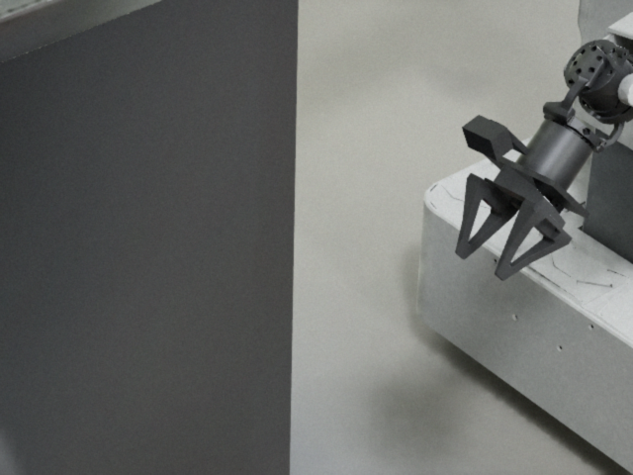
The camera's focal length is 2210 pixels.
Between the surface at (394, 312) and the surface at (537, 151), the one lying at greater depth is the surface at (394, 312).
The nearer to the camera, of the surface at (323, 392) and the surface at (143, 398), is the surface at (143, 398).
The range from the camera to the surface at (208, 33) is 1.74 meters.
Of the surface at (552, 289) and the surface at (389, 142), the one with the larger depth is the surface at (389, 142).
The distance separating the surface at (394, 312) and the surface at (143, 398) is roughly 1.25 meters.
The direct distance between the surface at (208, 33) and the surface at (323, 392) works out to 1.29 meters.
